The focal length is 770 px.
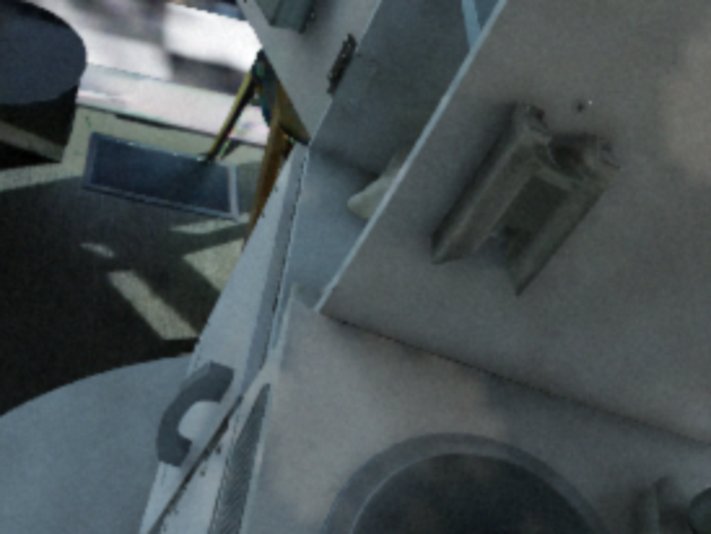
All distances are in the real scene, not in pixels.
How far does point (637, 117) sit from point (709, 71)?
1.37 inches

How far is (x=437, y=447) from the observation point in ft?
1.145

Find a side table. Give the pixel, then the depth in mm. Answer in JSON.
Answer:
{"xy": [27, 86], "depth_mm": 1572}

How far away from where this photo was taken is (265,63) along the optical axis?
77.18 inches

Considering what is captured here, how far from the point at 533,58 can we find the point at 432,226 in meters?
0.090

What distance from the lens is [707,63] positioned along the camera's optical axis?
0.269 meters

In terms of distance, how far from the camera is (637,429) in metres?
0.419

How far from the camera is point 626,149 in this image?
0.298 metres

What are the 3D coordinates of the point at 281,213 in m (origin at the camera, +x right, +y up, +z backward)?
(-0.053, 0.038, -0.552)

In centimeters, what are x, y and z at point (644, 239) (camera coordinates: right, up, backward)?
(13.0, 1.0, -33.0)

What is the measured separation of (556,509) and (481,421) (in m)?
0.060

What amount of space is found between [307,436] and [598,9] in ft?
0.677

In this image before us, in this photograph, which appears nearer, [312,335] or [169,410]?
[312,335]

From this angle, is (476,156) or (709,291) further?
(709,291)

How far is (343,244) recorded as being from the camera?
54.8cm

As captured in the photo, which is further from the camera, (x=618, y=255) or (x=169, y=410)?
(x=169, y=410)

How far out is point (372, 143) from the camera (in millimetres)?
602

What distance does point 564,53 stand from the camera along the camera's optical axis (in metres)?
0.271
